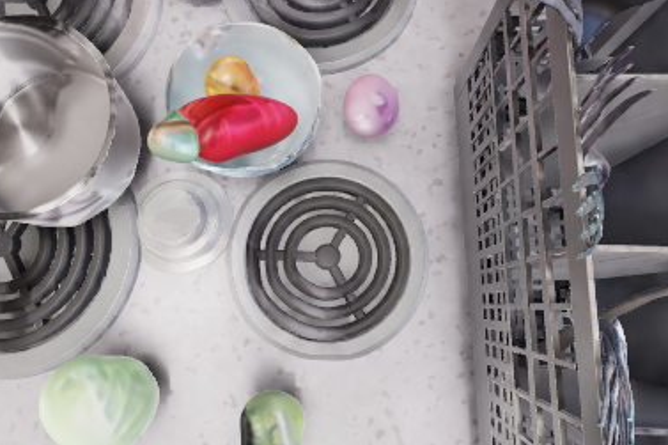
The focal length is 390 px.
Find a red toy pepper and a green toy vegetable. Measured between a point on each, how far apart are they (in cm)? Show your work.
Red toy pepper: pixel (185, 130), depth ≈ 19.2 cm
Green toy vegetable: pixel (277, 440), depth ≈ 19.6 cm
Offset across the image ≈ 15.9 cm
Depth offset = 19.6 − 19.2 = 0.4 cm
Total distance = √(offset across the image² + depth offset²) = √(15.9² + 0.4²) = 15.9 cm
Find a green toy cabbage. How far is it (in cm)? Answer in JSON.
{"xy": [91, 399], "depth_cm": 18.3}
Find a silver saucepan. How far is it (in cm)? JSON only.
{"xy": [57, 162], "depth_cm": 23.8}
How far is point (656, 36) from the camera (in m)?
0.177
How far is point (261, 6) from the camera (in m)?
0.249
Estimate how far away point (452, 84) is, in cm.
25.4
